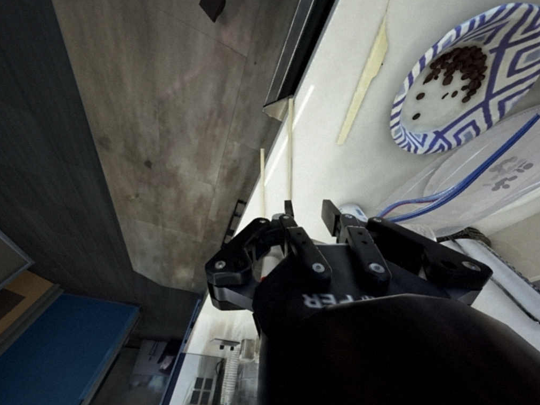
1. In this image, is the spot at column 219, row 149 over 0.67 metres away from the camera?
yes
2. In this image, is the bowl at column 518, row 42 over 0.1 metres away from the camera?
yes
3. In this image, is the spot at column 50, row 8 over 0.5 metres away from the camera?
yes
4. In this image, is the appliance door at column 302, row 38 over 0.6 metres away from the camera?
no
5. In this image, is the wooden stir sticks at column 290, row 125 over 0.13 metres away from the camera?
yes
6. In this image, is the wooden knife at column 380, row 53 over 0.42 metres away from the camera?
no
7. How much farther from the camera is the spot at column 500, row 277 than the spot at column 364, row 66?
It's 0.079 metres deeper.
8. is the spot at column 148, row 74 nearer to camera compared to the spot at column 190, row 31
no
